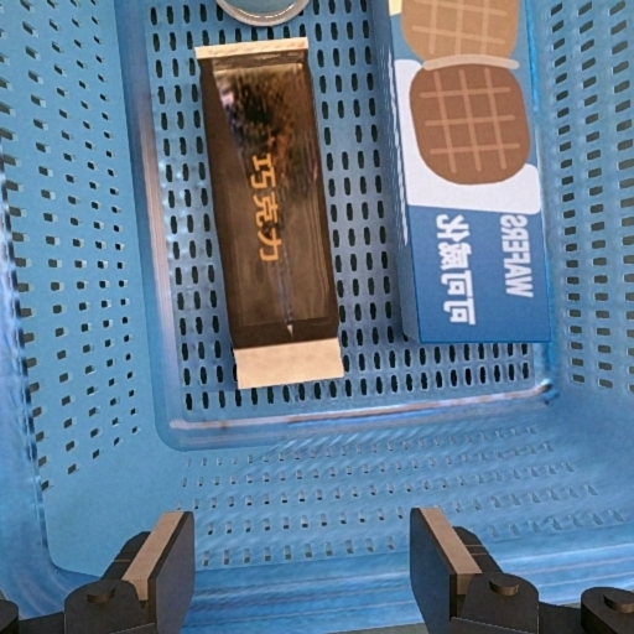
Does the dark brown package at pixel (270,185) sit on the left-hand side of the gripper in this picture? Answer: Yes.
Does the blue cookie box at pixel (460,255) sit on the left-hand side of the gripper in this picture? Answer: No.
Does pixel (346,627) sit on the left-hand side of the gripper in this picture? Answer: No.
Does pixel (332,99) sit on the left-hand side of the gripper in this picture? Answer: No.
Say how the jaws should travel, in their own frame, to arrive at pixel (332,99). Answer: Right by 1.5 centimetres, up by 15.4 centimetres, forward by 12.9 centimetres.
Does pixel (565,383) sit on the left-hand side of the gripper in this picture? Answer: No.
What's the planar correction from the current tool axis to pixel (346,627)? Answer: Right by 1.3 centimetres, down by 3.8 centimetres.
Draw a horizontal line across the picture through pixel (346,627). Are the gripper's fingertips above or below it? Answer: Above.
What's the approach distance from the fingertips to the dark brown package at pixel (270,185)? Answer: 9.3 centimetres.
